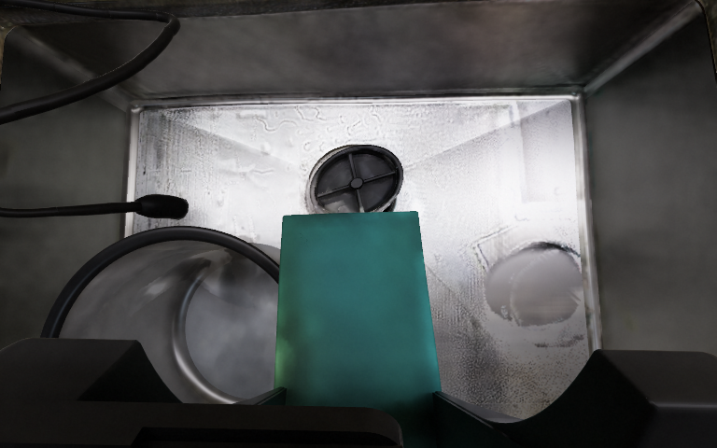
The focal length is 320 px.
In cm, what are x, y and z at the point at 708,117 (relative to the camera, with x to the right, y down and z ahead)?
(25.3, -7.7, 22.9)

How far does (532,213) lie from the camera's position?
350mm

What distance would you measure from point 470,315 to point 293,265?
254 millimetres

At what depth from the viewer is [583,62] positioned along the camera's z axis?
0.308 meters

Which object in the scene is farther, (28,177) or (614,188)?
(614,188)

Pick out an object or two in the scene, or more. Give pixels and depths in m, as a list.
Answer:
- dark gray sink stopper (347, 175): 0.349 m

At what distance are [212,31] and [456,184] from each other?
0.899 feet

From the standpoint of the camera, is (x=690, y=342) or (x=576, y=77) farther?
(x=576, y=77)

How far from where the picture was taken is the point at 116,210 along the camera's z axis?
0.270m

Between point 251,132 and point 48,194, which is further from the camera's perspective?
point 251,132

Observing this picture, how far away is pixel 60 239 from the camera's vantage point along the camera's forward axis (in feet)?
0.933

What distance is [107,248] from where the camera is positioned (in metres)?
0.215

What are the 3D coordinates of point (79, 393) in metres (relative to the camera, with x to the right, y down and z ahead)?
(-0.035, 0.021, 0.040)

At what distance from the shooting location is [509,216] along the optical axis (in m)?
0.351

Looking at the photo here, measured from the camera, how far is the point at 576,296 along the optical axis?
338mm

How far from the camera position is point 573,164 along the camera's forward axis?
35.2cm

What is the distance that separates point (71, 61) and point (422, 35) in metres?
0.319

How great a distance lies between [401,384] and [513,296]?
0.256 meters
